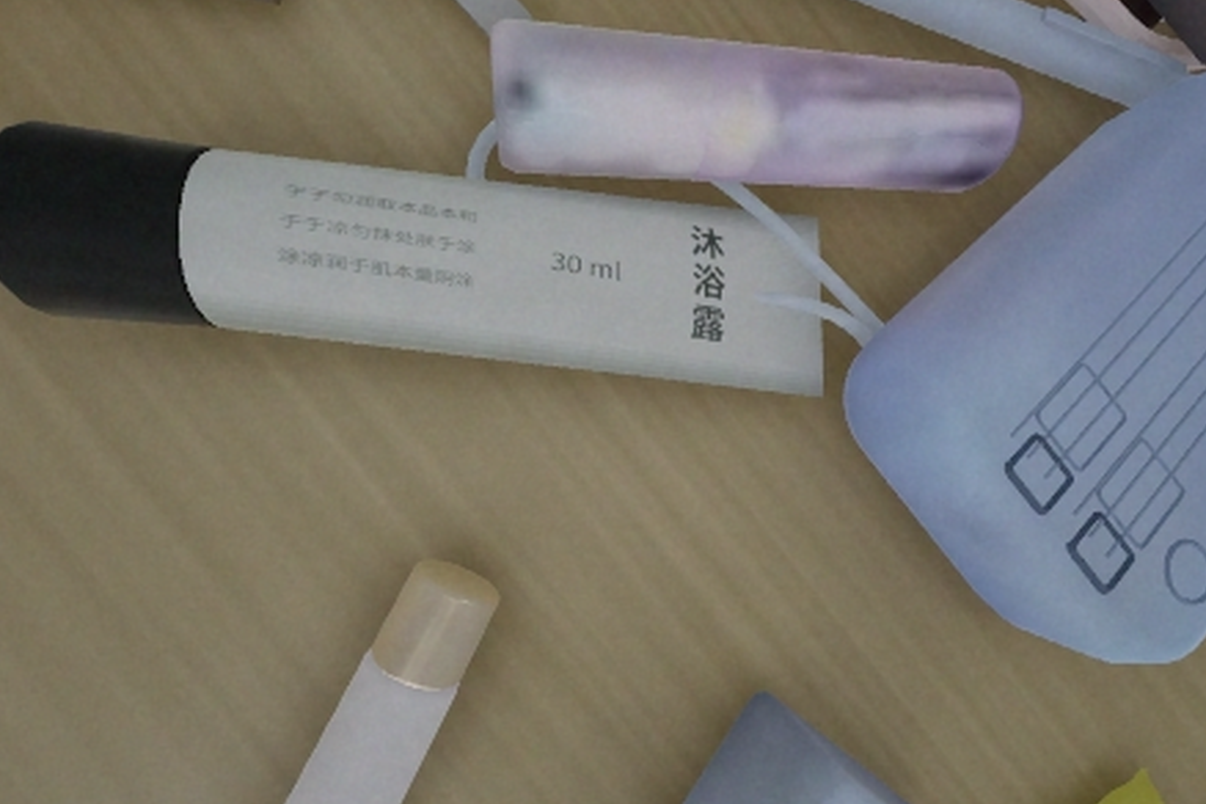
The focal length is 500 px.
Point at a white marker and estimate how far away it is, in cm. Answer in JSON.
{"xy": [337, 788], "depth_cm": 6.3}
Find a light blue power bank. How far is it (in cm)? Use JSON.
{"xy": [1102, 461], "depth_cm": 7.5}
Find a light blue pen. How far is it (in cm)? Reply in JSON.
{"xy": [967, 20], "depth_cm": 10.8}
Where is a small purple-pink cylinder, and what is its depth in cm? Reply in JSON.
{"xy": [934, 117], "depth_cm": 8.5}
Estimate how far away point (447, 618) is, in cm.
6.8
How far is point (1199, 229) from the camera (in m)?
0.085
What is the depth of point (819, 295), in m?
0.097
